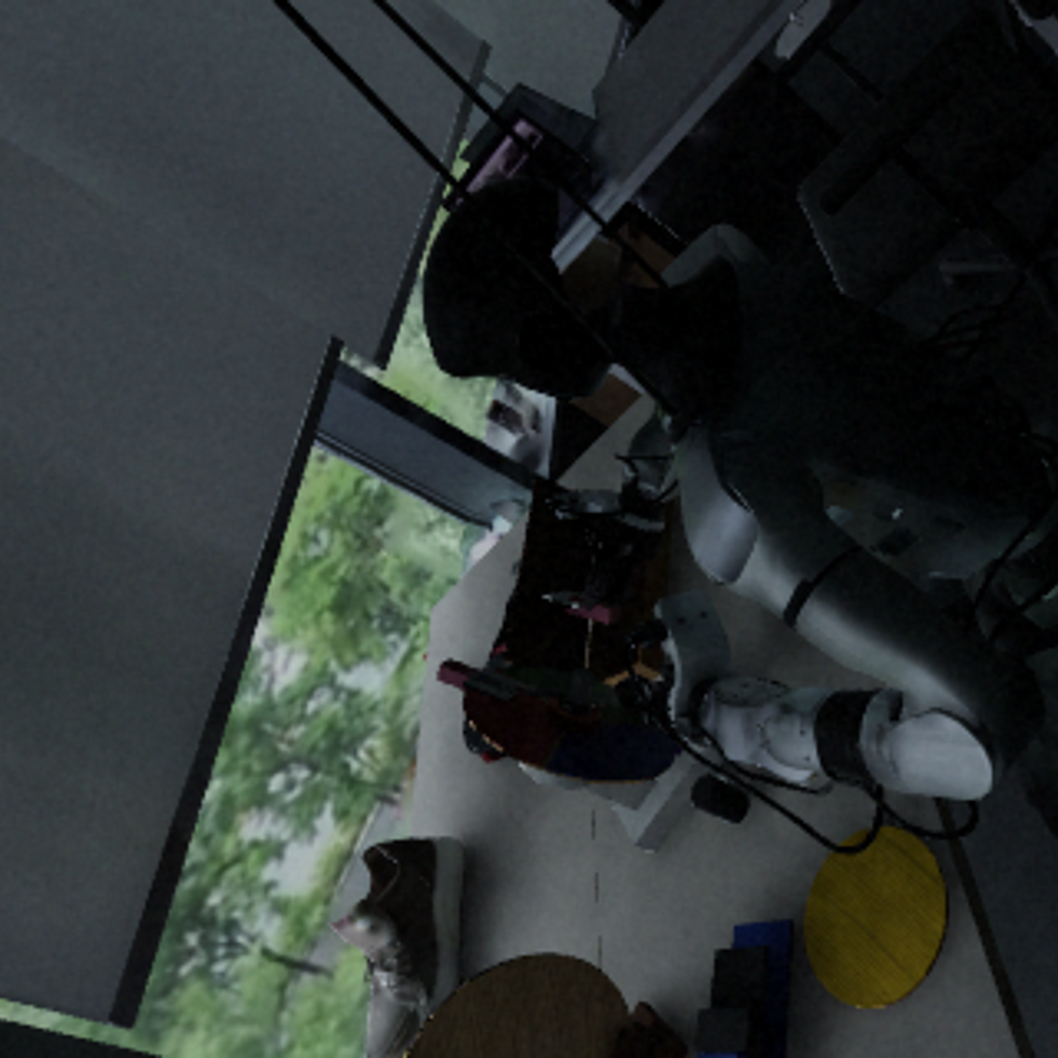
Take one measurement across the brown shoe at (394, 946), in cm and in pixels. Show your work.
Real size ≈ 12.7 cm
Endpoints: (350, 945), (462, 948)
Size in pixels = √((462 - 350)² + (948 - 945)²) = 112 px
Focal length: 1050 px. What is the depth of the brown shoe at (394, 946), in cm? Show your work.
Distance from the camera = focal length × real size / size in pixels = 1050 × 12.7 / 112 = 119.1 cm
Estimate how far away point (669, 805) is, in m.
1.00
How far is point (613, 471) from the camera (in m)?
1.48
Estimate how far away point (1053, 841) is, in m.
1.54
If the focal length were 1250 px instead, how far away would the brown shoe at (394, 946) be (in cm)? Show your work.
Distance from the camera = focal length × real size / size in pixels = 1250 × 12.7 / 112 = 141.7 cm
